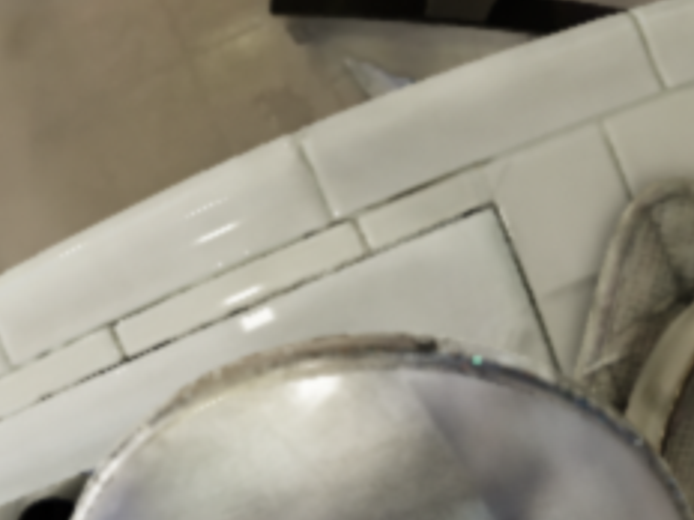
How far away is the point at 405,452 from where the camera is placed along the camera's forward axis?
116 millimetres

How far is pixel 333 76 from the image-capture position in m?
1.178

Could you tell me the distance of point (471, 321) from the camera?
0.263m

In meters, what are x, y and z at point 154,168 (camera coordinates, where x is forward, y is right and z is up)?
(1.184, -0.352, 0.171)

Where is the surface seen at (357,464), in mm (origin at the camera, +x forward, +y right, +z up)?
(117, 2, -37)

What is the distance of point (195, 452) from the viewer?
0.119 m

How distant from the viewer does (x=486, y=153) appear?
26.5cm

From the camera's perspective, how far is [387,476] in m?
0.116

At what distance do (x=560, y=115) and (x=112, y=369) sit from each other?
216 mm

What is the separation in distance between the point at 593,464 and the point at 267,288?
0.563ft

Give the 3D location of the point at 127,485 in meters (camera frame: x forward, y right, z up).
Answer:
(0.121, -0.044, -0.044)

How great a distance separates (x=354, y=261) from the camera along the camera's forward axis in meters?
0.266

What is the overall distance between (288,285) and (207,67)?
1012 millimetres

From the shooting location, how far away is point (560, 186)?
0.264 meters

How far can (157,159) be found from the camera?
1184 mm
